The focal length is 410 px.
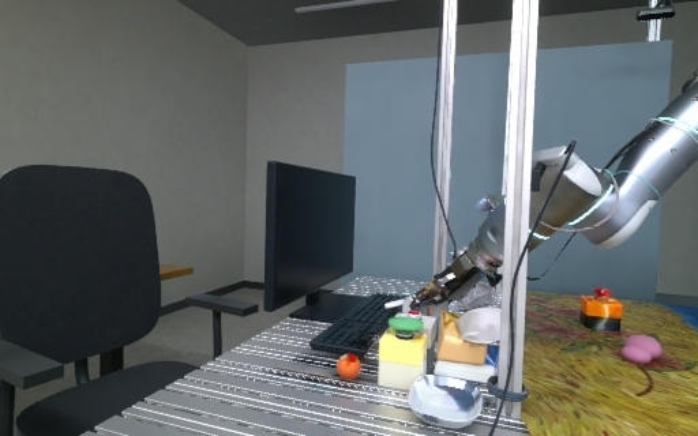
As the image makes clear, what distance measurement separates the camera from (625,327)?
3.327ft

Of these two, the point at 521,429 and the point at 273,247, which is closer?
the point at 521,429

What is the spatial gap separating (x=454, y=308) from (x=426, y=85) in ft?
2.706

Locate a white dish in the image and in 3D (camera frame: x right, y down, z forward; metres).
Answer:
[442,408], at (0.132, 0.269, 0.585)

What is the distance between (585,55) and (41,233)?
1.727 metres

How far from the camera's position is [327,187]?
3.710 feet

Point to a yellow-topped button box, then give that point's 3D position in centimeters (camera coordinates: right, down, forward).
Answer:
(401, 375), at (8.2, 24.7, 65.0)

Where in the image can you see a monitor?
(325, 247)

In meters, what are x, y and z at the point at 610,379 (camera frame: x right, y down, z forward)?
(0.447, 0.277, 0.709)

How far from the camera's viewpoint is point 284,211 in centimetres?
89.8

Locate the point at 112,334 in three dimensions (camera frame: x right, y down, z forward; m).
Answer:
(-0.722, 0.356, 1.262)

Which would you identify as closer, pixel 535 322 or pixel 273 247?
pixel 273 247

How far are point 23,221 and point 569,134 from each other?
164.4 centimetres

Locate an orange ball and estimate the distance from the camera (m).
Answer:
(345,368), 0.664 m

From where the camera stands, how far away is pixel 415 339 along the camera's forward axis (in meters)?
0.670

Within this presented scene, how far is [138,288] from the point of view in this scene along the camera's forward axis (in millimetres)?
1351

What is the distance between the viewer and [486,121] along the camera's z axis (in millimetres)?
1459

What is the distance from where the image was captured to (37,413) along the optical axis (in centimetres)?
104.4

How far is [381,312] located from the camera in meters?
1.009

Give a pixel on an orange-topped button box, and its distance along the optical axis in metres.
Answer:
(608, 320), 0.986 metres

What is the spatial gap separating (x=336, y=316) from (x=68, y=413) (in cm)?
72.7

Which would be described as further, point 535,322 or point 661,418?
point 535,322
